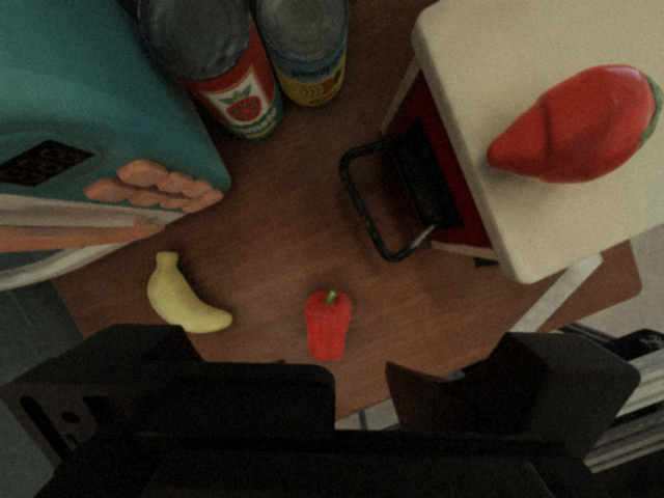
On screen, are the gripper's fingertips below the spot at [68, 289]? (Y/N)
Y
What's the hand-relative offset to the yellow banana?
left by 6.0 inches, then up by 1.1 inches, then forward by 1.9 inches
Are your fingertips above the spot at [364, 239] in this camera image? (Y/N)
N
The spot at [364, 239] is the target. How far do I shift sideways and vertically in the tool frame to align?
right by 1.2 inches, then up by 2.9 inches
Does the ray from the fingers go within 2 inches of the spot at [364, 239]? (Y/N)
N
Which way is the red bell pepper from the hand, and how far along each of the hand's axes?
left by 0.6 inches, then up by 0.7 inches, then forward by 1.2 inches
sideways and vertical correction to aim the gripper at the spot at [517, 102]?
right by 3.5 inches, then up by 6.5 inches
